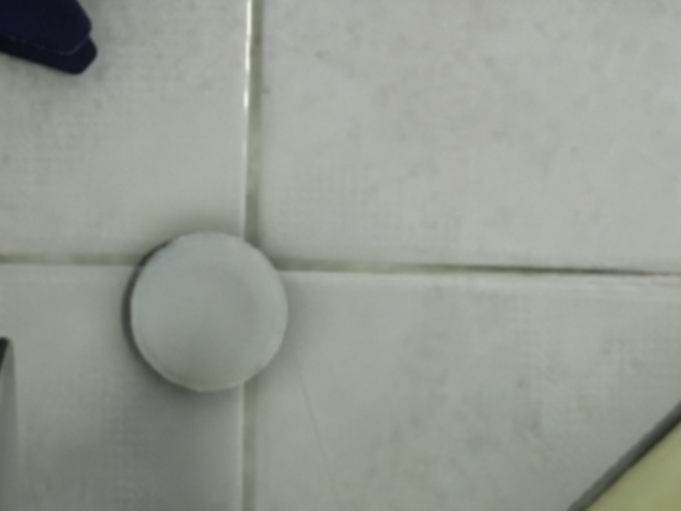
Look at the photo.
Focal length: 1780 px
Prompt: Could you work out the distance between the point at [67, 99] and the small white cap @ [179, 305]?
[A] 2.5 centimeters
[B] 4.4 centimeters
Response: B

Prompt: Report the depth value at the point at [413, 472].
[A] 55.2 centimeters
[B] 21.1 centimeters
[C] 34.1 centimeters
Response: C

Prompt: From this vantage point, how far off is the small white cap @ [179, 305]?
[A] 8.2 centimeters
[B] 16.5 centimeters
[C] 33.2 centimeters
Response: C

